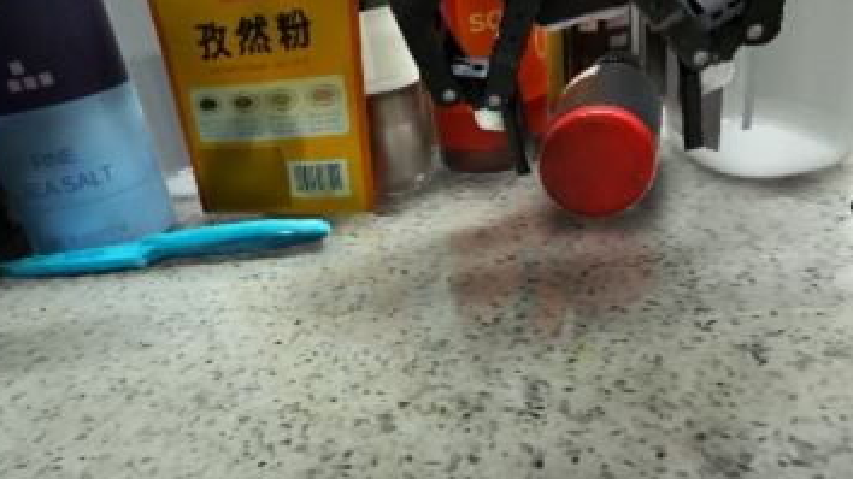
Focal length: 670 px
Query: How broad is the small dark sauce bottle seen at 620,157?
Options: 0.024 m | 0.048 m
Result: 0.048 m
Query: How far off is the small dark sauce bottle seen at 620,157 from whoever took this picture?
Options: 0.097 m | 0.165 m | 0.481 m | 0.282 m
Result: 0.282 m
Query: What's the depth of the turquoise knife seen at 263,234 in this frame?
Options: 0.077 m | 0.326 m | 0.158 m | 0.037 m
Result: 0.326 m
